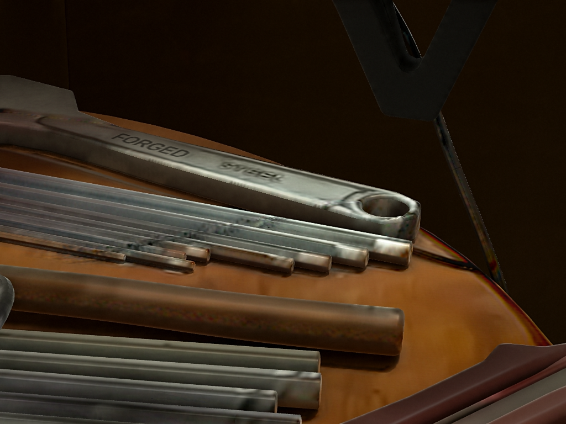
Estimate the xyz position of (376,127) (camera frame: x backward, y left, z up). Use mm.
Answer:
(-1020, -72, 65)

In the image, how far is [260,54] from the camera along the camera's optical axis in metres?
1.005

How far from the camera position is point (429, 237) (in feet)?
1.575

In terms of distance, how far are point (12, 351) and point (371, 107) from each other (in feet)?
2.161

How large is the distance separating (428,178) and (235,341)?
63.9 centimetres

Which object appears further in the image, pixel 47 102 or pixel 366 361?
pixel 47 102

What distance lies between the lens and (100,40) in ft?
3.324

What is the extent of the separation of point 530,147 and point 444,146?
57.0 cm

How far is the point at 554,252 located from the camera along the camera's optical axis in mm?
1049

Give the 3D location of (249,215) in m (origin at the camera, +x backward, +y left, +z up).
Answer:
(-0.474, 0.012, -0.001)

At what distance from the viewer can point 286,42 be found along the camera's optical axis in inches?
39.31

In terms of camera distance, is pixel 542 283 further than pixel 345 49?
Yes

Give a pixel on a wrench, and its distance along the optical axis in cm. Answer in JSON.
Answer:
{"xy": [321, 199], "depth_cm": 48.1}

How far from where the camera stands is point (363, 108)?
101.4 centimetres

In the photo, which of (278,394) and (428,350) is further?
(428,350)

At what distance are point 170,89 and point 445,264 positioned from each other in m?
0.592

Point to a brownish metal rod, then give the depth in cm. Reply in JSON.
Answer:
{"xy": [145, 309], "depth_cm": 40.6}

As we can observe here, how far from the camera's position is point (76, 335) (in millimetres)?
391

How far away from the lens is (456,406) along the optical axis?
357 mm
